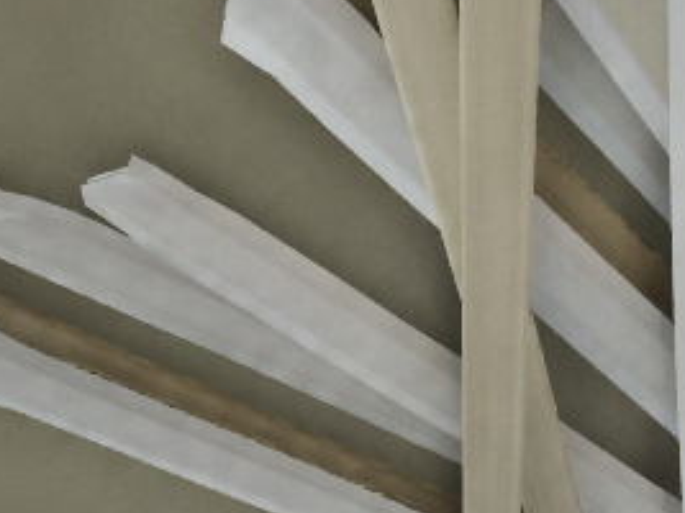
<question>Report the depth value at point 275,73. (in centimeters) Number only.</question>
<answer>8.9</answer>
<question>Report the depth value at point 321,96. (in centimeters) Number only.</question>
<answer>9.0</answer>
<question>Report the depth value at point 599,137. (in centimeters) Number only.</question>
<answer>9.0</answer>
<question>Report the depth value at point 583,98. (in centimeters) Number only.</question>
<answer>8.8</answer>
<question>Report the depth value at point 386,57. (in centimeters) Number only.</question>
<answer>8.7</answer>
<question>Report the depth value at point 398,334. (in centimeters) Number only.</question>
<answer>10.6</answer>
